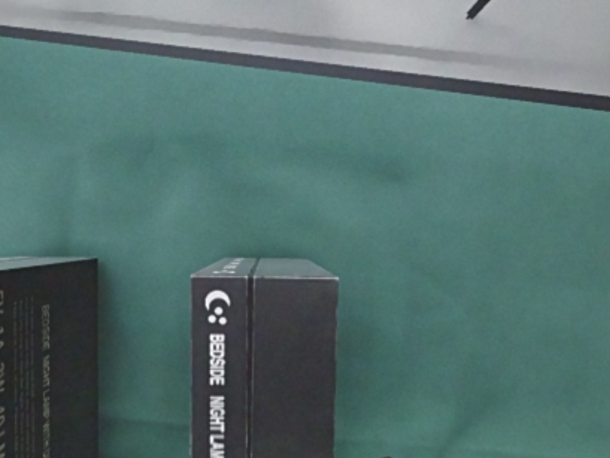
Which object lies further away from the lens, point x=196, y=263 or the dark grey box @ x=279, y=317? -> point x=196, y=263
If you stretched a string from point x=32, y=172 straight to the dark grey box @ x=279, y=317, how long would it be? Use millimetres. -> about 189mm
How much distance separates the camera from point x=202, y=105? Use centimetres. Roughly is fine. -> about 19cm
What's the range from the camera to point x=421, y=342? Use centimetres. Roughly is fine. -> about 21cm
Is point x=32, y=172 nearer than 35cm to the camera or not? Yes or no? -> yes
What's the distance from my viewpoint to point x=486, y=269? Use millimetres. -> about 213mm
